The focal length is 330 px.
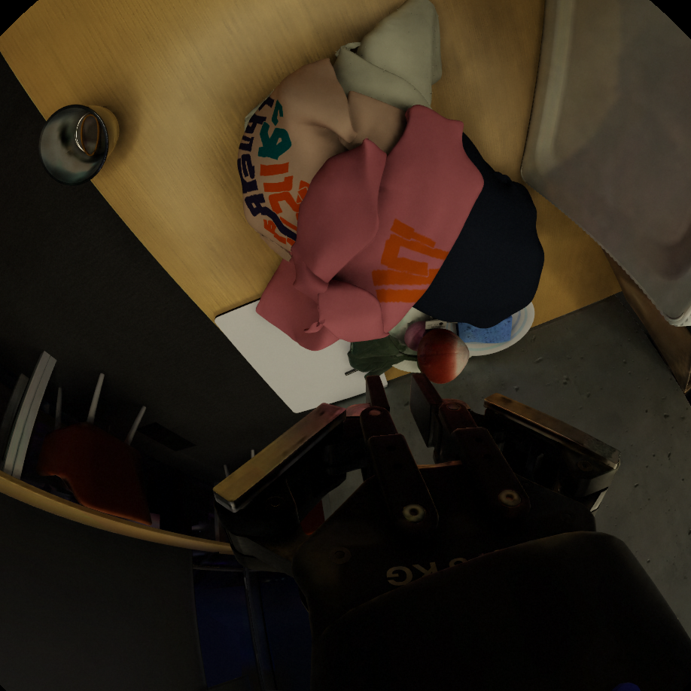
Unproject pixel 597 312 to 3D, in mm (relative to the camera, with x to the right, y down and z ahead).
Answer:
(539, -78, 552)

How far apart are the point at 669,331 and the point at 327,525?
56.2cm

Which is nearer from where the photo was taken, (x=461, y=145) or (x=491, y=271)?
(x=461, y=145)

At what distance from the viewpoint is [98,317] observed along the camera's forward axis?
1198 mm

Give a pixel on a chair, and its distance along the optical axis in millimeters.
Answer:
(101, 488), 1086 millimeters

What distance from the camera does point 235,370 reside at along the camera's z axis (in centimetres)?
166.7

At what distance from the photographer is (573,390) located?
1.602 ft

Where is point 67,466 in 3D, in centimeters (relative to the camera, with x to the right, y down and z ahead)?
(-130.2, 54.5, 105.2)

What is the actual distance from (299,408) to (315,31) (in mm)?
612

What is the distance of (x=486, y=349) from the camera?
566 millimetres

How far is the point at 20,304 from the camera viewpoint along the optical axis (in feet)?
3.269

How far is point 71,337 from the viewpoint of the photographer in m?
1.234

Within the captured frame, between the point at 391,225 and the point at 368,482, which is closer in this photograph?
the point at 368,482

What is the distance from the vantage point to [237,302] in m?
0.423

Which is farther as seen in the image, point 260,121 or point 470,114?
point 470,114

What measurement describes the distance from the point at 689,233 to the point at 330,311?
29.6 cm

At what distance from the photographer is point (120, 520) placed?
132.2 centimetres

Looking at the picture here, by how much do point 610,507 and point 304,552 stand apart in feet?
1.833

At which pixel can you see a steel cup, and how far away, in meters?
[64, 152], 0.196 meters
